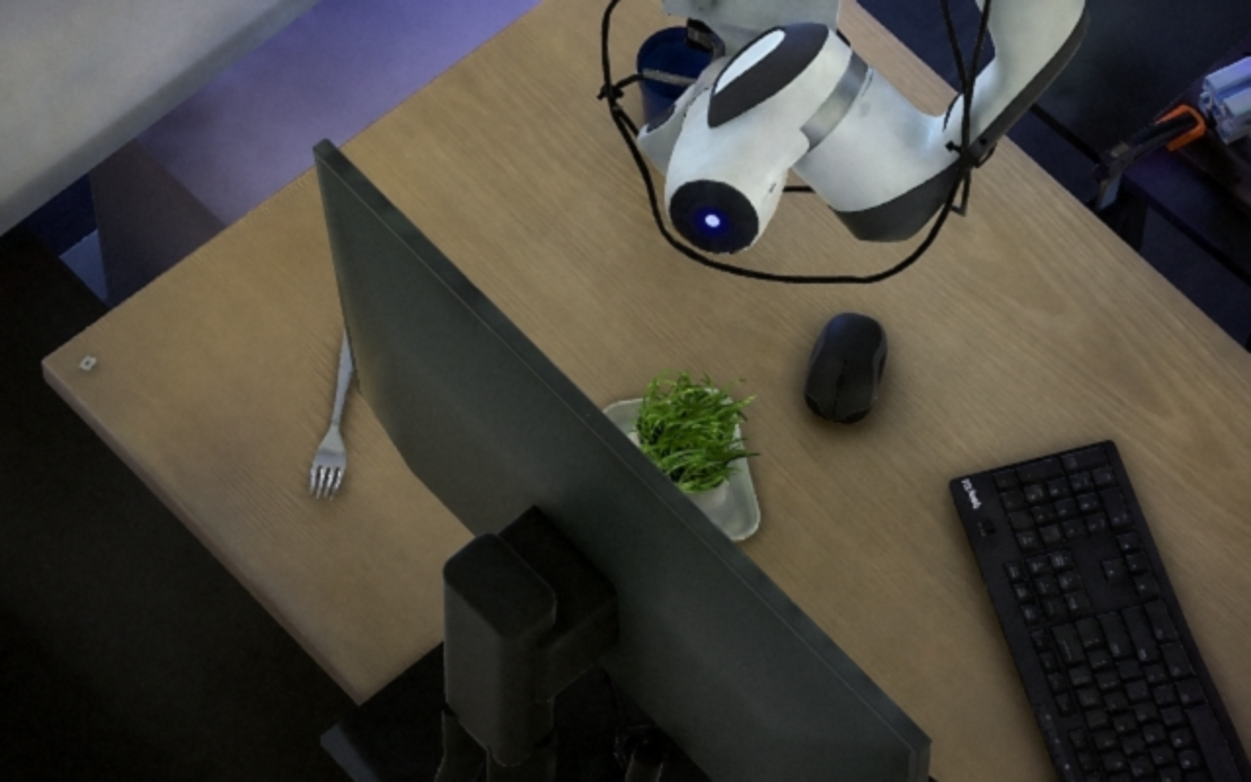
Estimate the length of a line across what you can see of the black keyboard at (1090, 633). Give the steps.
Physical size ~ 14.2 cm
Edges: (1014, 662), (1178, 601)
Size in the image = sqrt((1178 - 1014)**2 + (662 - 601)**2) = 175 px
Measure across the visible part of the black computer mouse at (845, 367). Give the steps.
Physical size ~ 6.0 cm
Edges: (809, 358), (881, 376)
Size in the image = sqrt((881 - 809)**2 + (376 - 358)**2) = 74 px
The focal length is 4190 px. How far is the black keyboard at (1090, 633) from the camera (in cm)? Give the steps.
Distance from the camera = focal length * physical size / size in the image = 4190 * 14.2 / 175 = 340.0 cm
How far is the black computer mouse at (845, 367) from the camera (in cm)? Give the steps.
Distance from the camera = focal length * physical size / size in the image = 4190 * 6.0 / 74 = 339.7 cm
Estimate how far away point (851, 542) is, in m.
3.334
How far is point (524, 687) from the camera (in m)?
2.929
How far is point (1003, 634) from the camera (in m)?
3.280
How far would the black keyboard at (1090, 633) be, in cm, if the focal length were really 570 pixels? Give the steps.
Distance from the camera = focal length * physical size / size in the image = 570 * 14.2 / 175 = 46.3 cm
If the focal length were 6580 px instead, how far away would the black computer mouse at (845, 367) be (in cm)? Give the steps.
Distance from the camera = focal length * physical size / size in the image = 6580 * 6.0 / 74 = 533.5 cm
